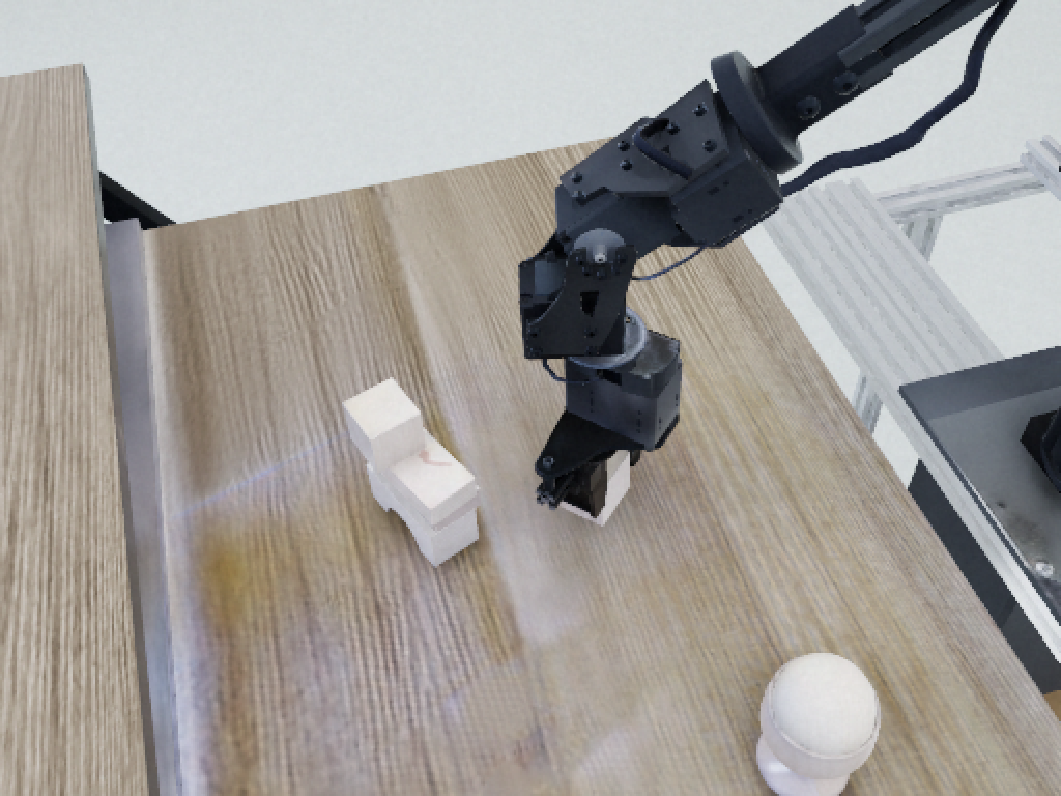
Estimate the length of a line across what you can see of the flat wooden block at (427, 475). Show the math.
Real size ~ 3.7 cm
Endpoints: (408, 456), (459, 507)
Apparent size = sqrt((459 - 408)**2 + (507 - 456)**2) = 72 px
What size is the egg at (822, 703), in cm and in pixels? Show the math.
Real size ~ 4.2 cm
Endpoints: (773, 703), (876, 703)
Apparent size = 876 - 773 = 103 px
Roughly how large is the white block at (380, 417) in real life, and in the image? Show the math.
Real size ~ 3.9 cm
Endpoints: (366, 391), (404, 458)
Apparent size = sqrt((404 - 366)**2 + (458 - 391)**2) = 77 px
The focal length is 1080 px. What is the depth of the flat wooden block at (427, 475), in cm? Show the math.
Distance from the camera = focal length * real size / apparent size = 1080 * 3.7 / 72 = 55.5 cm
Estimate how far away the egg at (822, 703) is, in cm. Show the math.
Distance from the camera = focal length * real size / apparent size = 1080 * 4.2 / 103 = 44.0 cm
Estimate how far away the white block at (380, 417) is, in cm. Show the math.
Distance from the camera = focal length * real size / apparent size = 1080 * 3.9 / 77 = 54.7 cm
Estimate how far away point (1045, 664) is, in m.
1.029
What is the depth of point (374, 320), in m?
0.707
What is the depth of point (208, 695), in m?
0.535
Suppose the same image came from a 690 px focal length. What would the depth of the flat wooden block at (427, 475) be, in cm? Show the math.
Distance from the camera = focal length * real size / apparent size = 690 * 3.7 / 72 = 35.5 cm
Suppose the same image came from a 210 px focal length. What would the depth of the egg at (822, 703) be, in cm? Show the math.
Distance from the camera = focal length * real size / apparent size = 210 * 4.2 / 103 = 8.6 cm
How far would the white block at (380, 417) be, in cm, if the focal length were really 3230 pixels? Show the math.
Distance from the camera = focal length * real size / apparent size = 3230 * 3.9 / 77 = 163.6 cm
